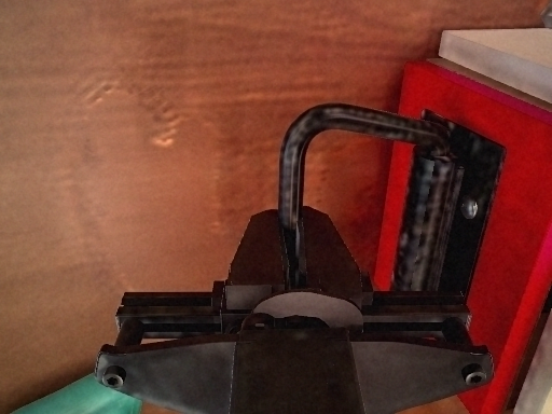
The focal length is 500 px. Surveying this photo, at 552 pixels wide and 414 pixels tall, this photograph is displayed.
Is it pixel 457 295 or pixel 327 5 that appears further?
pixel 327 5

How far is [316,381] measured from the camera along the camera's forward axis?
4.34 inches

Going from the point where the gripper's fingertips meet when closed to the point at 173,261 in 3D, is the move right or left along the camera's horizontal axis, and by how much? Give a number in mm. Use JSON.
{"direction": "left", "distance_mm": 49}

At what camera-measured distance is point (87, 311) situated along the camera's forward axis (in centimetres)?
21.4

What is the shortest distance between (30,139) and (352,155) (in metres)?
0.124

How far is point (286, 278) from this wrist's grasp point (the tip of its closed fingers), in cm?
3.8

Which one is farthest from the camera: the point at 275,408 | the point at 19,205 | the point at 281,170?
the point at 19,205

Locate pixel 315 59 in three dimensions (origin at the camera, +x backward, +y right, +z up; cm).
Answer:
(-18.8, 1.5, 5.5)

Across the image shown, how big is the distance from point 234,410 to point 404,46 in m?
0.151

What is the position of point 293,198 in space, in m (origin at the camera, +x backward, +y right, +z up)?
(-0.163, 0.006, 0.003)

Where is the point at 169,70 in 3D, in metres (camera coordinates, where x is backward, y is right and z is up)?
(-0.176, -0.037, 0.048)

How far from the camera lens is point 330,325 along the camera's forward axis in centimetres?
13.1

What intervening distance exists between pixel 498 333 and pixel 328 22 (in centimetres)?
12.2

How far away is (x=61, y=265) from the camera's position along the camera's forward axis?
20.1 cm

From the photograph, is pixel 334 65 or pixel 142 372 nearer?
pixel 142 372

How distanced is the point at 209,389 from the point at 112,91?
0.347 feet

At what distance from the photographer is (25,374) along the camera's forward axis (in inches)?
8.72

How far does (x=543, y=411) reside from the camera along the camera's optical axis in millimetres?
159

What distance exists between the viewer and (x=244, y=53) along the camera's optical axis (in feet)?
0.589

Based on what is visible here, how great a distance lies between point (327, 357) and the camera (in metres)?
0.116

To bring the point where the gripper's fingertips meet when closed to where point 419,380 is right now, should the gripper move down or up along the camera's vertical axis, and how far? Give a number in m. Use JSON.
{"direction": "down", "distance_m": 0.035}

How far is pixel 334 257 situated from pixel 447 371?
43 mm

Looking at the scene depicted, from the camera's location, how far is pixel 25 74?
164 mm

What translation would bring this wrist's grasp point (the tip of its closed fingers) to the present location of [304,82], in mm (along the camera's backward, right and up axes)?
(-8, 6, 57)

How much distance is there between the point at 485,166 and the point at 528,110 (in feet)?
0.069

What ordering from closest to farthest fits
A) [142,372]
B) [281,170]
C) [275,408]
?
[275,408], [142,372], [281,170]
